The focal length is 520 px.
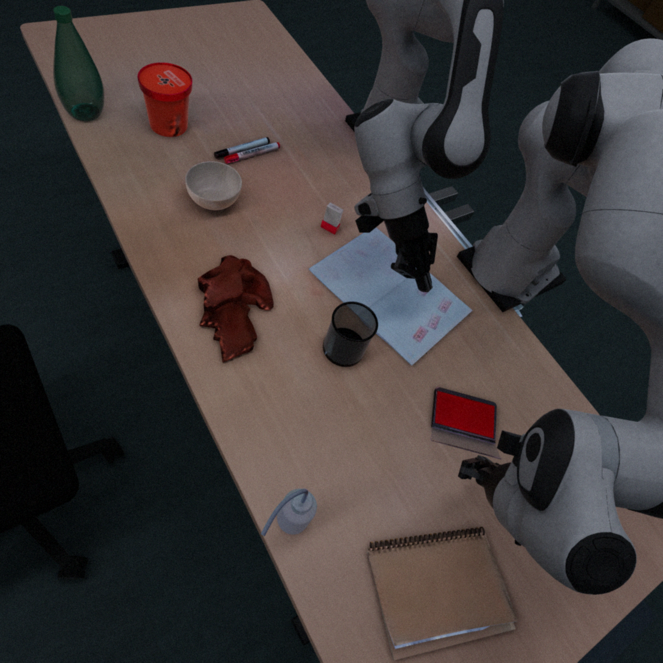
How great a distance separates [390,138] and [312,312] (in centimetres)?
37.4

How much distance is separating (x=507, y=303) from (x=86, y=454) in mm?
1166

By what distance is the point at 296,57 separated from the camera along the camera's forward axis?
1.511 metres

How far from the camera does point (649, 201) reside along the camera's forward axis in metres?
0.499

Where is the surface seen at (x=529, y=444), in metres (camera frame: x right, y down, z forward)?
(0.222, 0.126, 0.587)

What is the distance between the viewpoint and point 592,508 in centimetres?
51.5

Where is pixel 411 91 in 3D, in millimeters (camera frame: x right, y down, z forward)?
(187, -562, 1228)

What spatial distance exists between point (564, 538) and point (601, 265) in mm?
274

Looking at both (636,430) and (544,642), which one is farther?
(544,642)

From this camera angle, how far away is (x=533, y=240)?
3.393 ft

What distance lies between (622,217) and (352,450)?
57.5 centimetres

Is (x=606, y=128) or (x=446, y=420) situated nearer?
(x=606, y=128)

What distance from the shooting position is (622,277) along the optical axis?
0.520m

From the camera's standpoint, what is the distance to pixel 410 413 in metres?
0.980

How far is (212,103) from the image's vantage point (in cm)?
133.2

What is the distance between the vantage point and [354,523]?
2.804 feet

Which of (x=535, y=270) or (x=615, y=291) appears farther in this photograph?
(x=535, y=270)
